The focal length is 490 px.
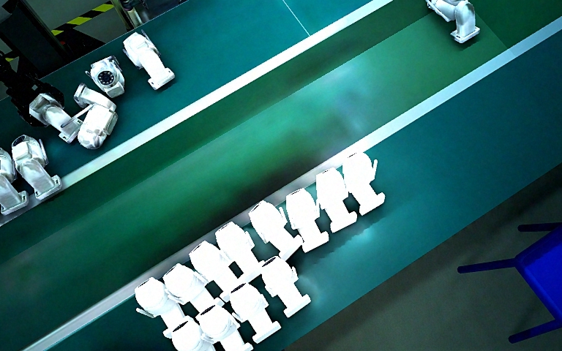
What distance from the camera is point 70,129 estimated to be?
159.4 cm

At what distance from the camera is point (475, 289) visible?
7.069 ft

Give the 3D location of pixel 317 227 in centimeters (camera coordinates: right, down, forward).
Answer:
(11.6, 16.2, 153.1)

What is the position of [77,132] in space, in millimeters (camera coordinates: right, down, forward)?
(-673, -141, 1610)

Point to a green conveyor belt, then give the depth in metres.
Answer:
(382, 49), 1.715 metres

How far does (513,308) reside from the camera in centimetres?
212.7

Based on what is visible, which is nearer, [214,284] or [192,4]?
[214,284]

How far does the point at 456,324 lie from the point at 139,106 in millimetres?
1592

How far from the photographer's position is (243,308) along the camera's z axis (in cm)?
130.3

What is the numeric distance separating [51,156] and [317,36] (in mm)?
999

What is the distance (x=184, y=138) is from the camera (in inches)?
64.23

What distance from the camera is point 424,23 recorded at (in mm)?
1742

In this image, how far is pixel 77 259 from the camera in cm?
152.0

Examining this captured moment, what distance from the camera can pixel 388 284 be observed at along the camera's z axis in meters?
2.17

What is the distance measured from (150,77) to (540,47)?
4.477 feet

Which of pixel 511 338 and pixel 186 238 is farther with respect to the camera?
pixel 511 338

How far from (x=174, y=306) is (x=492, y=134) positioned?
1150 millimetres

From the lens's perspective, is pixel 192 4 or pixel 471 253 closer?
pixel 192 4
